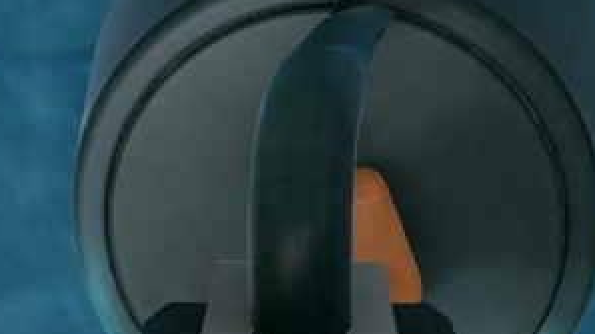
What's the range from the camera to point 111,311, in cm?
20.3 cm
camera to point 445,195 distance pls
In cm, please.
19.2 cm
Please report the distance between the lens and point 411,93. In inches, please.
7.4 in
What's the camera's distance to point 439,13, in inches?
7.3 in
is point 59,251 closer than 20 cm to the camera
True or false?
false
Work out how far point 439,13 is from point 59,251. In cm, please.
12.6 cm
